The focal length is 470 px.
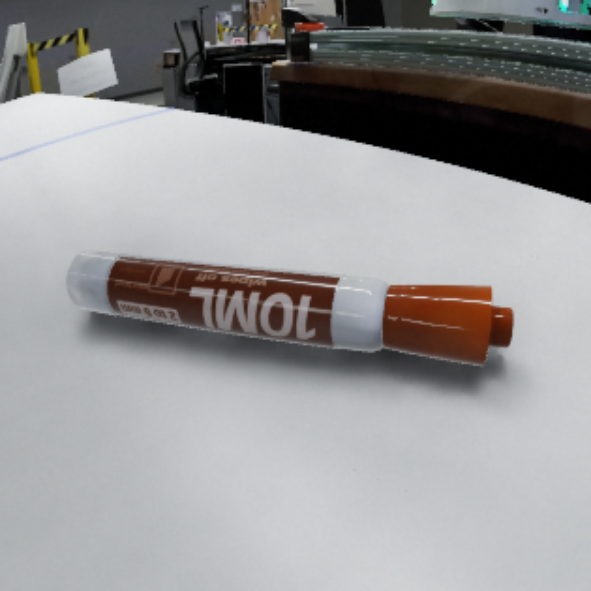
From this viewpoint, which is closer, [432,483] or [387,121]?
[432,483]

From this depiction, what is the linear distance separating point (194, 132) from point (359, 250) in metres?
0.249

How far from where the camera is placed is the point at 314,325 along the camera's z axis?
0.339ft

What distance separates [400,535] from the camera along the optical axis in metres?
0.069

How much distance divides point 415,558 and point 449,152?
1.368ft

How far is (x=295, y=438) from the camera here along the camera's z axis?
91 millimetres

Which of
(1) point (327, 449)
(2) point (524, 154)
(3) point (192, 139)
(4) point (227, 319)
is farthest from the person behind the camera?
(2) point (524, 154)

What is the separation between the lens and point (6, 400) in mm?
106

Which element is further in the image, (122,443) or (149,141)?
(149,141)

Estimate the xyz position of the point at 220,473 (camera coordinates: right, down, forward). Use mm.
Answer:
(-15, 34, 85)

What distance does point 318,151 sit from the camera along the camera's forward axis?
0.881 ft

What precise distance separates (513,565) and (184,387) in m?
0.078

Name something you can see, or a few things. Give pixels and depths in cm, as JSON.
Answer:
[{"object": "orange brown marker", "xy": [197, 303], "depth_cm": 11.3}]

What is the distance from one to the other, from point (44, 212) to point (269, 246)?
0.473 feet

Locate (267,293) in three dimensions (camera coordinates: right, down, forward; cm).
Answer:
(-0.6, 0.0, 10.7)

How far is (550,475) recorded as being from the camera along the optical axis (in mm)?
73

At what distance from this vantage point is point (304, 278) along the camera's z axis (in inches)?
4.21

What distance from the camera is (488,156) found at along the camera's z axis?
38.2 centimetres
